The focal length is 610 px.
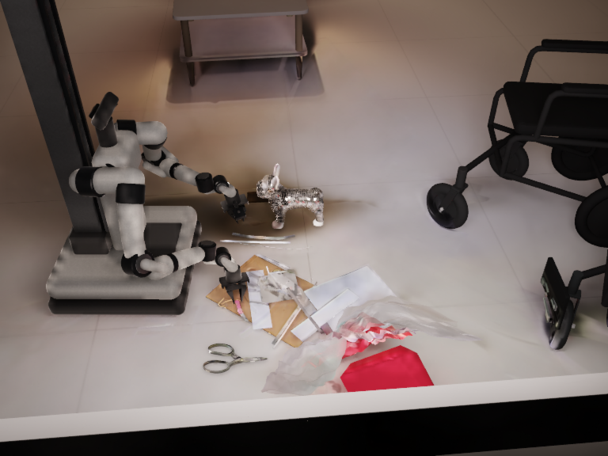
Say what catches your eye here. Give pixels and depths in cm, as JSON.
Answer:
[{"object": "brown cardboard sheet", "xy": [279, 313], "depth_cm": 225.2}, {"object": "white paper sheet", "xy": [355, 283], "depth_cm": 237.6}, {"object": "clear plastic bag", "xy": [340, 343], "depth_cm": 191.8}, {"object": "black wheelchair", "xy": [578, 151], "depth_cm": 274.3}]

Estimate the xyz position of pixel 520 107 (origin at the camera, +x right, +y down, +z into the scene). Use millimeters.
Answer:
(842, -470, 2383)

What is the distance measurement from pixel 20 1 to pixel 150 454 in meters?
1.283

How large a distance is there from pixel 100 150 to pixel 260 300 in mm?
790

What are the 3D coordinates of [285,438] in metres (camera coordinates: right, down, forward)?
(-0.032, 0.365, 1.058)

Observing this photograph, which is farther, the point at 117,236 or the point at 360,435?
the point at 117,236

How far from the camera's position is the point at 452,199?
2.499 m

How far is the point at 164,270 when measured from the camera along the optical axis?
196.4cm

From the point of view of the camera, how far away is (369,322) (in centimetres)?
202.4

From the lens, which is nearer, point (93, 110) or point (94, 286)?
point (93, 110)

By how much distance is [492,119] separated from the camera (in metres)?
2.680

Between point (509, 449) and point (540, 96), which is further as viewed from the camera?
point (540, 96)

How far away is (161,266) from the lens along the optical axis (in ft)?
6.407

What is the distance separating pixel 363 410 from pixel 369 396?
0.036 meters

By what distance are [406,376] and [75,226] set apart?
1258 millimetres

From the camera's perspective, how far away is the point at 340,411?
121.2cm

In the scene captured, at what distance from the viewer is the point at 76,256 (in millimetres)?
2230

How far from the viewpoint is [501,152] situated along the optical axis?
2.849 m
